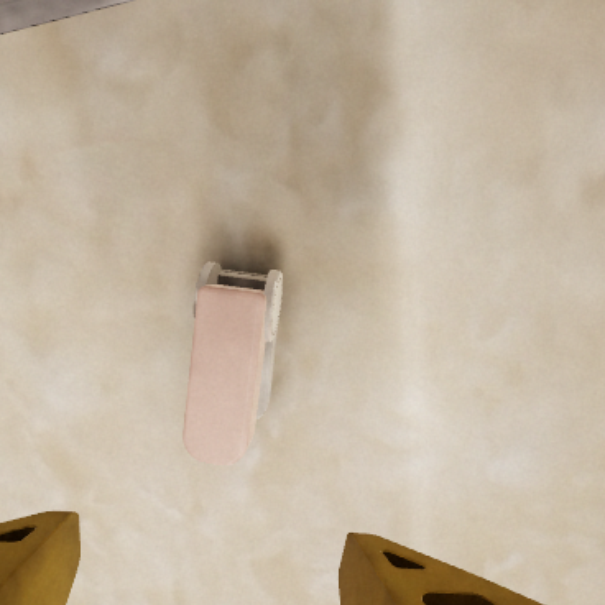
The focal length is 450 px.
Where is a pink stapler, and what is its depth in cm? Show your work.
Position in the image: (237, 397)
Opposite edges: (218, 464), (240, 271)
Size in the image = √((240 - 218)² + (464 - 271)²) = 194 px
True size ≈ 7.0 cm
Distance = focal length · true size / size in the image = 450 · 7.0 / 194 = 16.2 cm
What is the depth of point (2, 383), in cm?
21.5
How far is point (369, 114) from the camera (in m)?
0.15
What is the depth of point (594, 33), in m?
0.13
